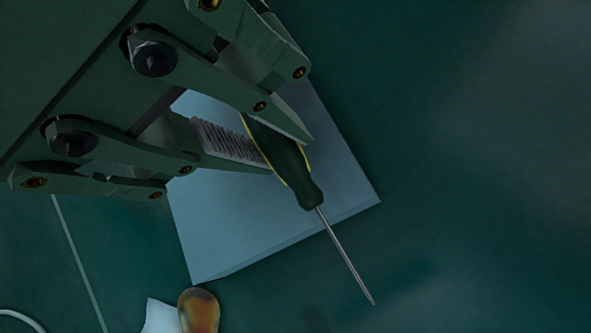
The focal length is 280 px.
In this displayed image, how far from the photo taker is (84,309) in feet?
1.094

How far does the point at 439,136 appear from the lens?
0.744 ft

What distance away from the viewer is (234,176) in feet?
0.780

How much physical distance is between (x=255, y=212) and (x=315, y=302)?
0.093 meters

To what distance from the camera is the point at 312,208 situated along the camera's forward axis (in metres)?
0.168

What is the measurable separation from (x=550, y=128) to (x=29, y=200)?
24.14 inches

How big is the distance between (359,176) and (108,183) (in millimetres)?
148

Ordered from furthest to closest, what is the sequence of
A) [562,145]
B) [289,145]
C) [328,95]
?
[328,95] → [562,145] → [289,145]

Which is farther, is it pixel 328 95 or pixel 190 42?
pixel 328 95

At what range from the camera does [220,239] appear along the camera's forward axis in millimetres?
231

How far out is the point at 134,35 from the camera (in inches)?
2.63

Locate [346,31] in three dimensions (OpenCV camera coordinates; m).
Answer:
(0.050, -0.130, 0.275)

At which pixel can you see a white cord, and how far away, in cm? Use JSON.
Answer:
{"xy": [42, 331], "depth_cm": 34.7}

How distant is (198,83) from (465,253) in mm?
213

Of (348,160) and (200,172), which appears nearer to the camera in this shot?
(348,160)

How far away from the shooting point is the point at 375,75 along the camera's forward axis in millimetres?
256

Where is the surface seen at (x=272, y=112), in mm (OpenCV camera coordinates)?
(-11, -24, 129)

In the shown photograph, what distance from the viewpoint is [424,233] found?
8.56 inches
